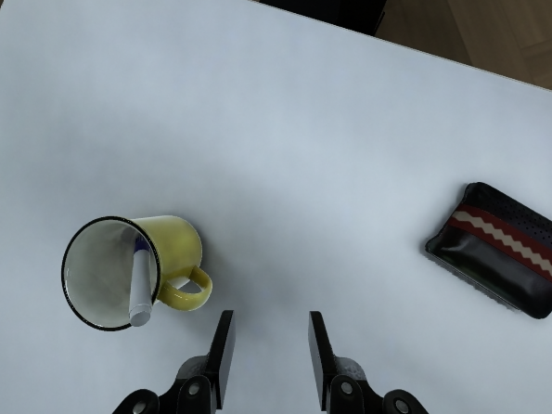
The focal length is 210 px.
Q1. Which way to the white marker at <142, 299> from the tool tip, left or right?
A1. Easy: left.

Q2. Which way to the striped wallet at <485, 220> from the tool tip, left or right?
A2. Easy: right.

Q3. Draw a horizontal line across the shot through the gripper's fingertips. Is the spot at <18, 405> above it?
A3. No.

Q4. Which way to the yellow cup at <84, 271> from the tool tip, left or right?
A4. Easy: left.

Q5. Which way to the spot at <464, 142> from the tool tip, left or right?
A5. Easy: right.

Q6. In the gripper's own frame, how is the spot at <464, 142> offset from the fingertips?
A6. In the tool frame, the offset from the fingertips to the spot at <464, 142> is 20.5 cm right, 10.9 cm up and 12.1 cm forward.

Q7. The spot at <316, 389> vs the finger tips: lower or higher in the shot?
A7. In the shot, the spot at <316, 389> appears lower than the finger tips.

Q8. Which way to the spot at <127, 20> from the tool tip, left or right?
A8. Easy: left.

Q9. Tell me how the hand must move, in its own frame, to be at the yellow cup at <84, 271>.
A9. Shift 17.8 cm left, 1.1 cm down and 6.8 cm forward.

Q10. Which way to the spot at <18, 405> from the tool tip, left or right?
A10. Easy: left.

